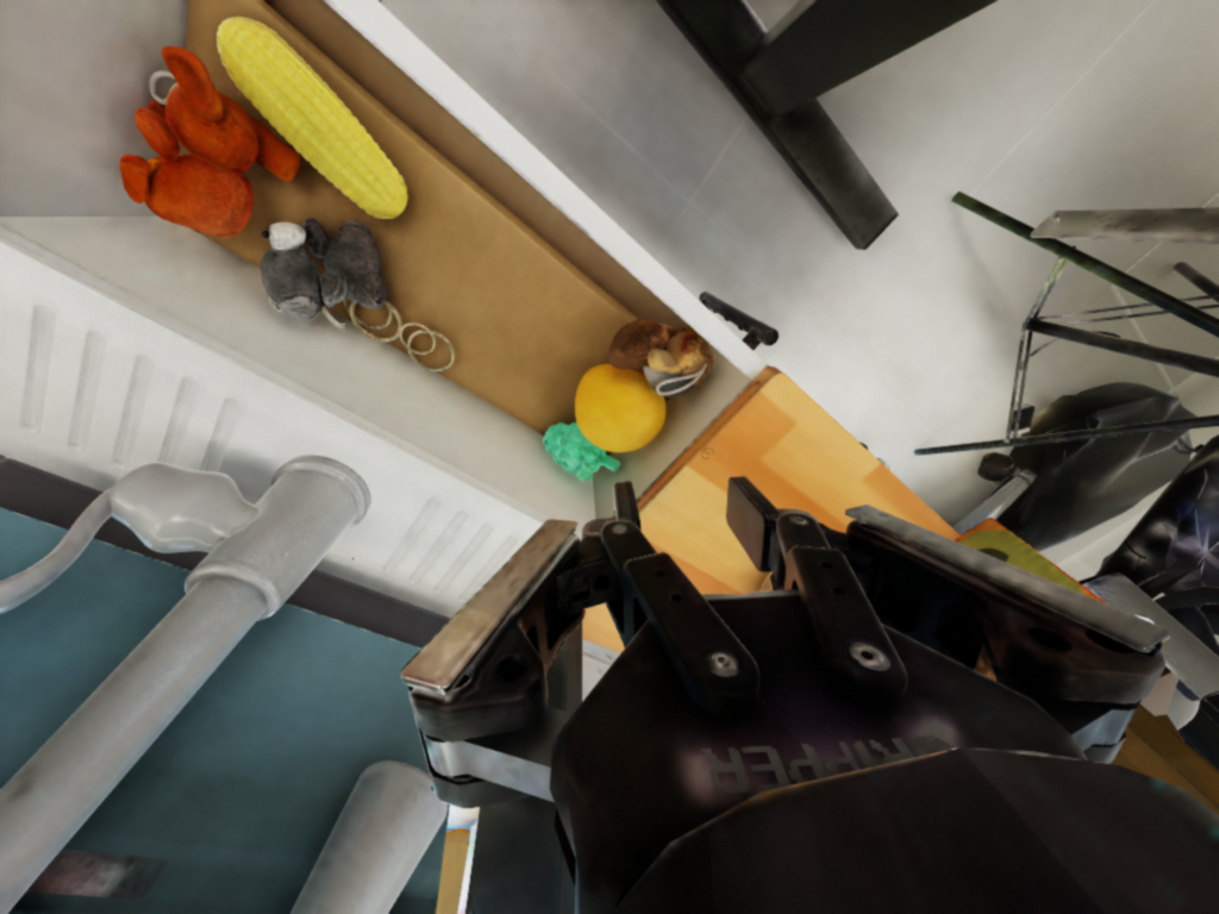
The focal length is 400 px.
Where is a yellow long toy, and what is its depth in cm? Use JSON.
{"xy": [262, 49], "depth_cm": 18.1}
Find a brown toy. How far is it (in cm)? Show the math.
Position in the image: (657, 343)
Opposite edges: (646, 379), (677, 328)
Apparent size = √((677 - 646)² + (379 - 328)²) = 60 px
Actual size ≈ 4.1 cm
Depth = focal length · actual size / apparent size = 400 · 4.1 / 60 = 27.3 cm
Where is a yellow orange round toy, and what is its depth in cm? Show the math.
Position in the image: (604, 414)
Opposite edges: (575, 399), (664, 421)
Apparent size = √((664 - 575)² + (421 - 399)²) = 92 px
Actual size ≈ 6.5 cm
Depth = focal length · actual size / apparent size = 400 · 6.5 / 92 = 28.3 cm
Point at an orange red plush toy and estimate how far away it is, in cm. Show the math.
Position in the image: (210, 127)
Opposite edges: (141, 203), (237, 103)
Apparent size = √((237 - 141)² + (203 - 103)²) = 139 px
Actual size ≈ 6.8 cm
Depth = focal length · actual size / apparent size = 400 · 6.8 / 139 = 19.6 cm
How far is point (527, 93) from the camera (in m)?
0.580
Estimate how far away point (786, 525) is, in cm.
11.9
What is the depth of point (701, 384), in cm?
28.0
